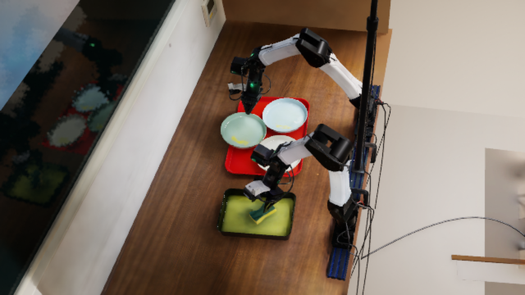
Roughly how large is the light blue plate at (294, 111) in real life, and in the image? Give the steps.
Actual size: about 18.2 cm
Opposite edges: (262, 115), (306, 115)
Size in the image = 306 - 262 = 44 px
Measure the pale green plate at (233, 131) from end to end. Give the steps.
Actual size: about 18.5 cm
Opposite edges: (220, 130), (266, 130)
Size in the image = 266 - 220 = 46 px
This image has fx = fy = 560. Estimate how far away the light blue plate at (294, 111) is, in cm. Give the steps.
Distance = focal length * actual size / size in the image = 560 * 18.2 / 44 = 231.6 cm
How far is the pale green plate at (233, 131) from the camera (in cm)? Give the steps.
Distance = focal length * actual size / size in the image = 560 * 18.5 / 46 = 225.2 cm
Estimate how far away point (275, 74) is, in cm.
249.4
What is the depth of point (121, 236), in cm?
200.6
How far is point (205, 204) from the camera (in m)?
2.10
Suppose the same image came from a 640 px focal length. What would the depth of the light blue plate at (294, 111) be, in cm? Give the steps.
Distance = focal length * actual size / size in the image = 640 * 18.2 / 44 = 264.7 cm
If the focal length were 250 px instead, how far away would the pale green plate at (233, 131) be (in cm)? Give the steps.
Distance = focal length * actual size / size in the image = 250 * 18.5 / 46 = 100.5 cm
